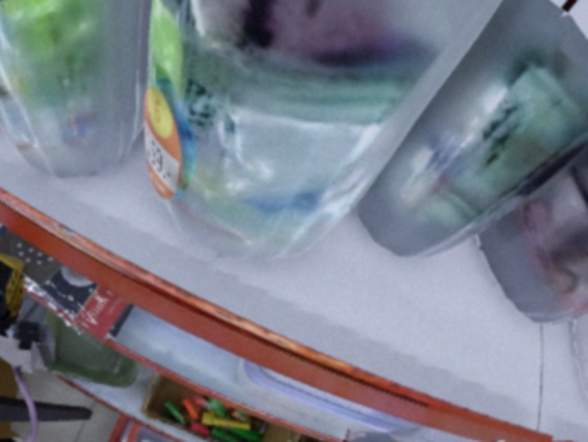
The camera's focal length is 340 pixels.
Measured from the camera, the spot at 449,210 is 6.1 inches away.
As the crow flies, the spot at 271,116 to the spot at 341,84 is 0.8 inches.
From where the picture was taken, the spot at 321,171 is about 4.1 inches away.
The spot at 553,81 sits 3.6 inches from the camera.
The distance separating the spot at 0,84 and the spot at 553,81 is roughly 8.5 inches.
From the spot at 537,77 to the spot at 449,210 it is 3.1 inches.
